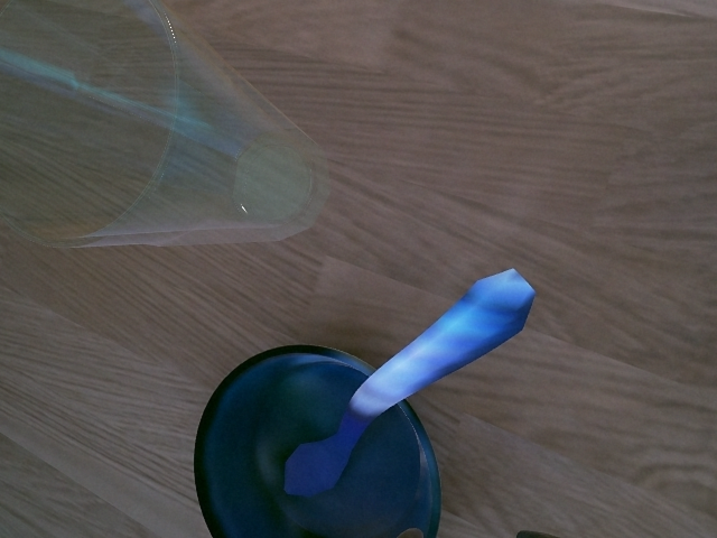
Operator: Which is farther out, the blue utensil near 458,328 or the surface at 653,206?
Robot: the surface at 653,206
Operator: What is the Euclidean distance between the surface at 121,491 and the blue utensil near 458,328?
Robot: approx. 263 mm
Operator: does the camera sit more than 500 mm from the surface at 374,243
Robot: no
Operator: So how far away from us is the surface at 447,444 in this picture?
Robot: approx. 233 mm
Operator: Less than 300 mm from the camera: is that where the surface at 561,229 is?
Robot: yes
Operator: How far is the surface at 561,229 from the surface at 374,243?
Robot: approx. 91 mm
